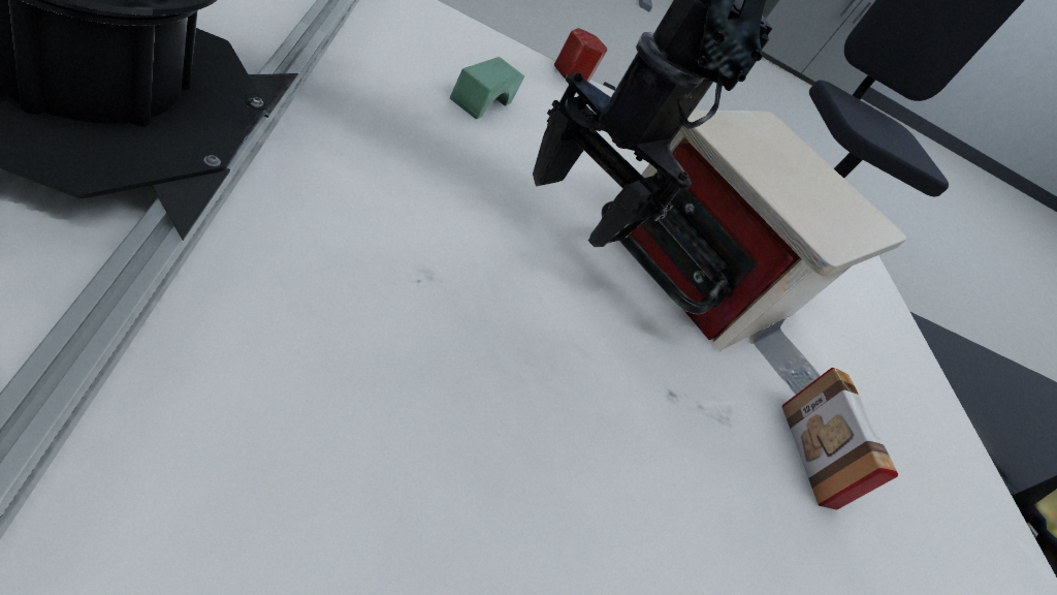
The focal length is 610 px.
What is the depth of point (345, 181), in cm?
38.5
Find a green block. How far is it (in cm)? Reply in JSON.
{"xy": [468, 86], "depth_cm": 49.2}
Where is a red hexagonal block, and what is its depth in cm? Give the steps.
Pixel: (580, 56)
Edge pixels: (562, 47), (597, 66)
Size in pixels = √((597 − 562)² + (66 − 47)²) = 40 px
True size ≈ 4.1 cm
Distance = focal length × true size / size in pixels = 610 × 4.1 / 40 = 62.5 cm
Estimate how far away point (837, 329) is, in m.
0.548
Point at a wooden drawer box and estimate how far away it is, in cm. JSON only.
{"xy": [768, 184], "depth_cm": 41.0}
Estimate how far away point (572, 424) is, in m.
0.338
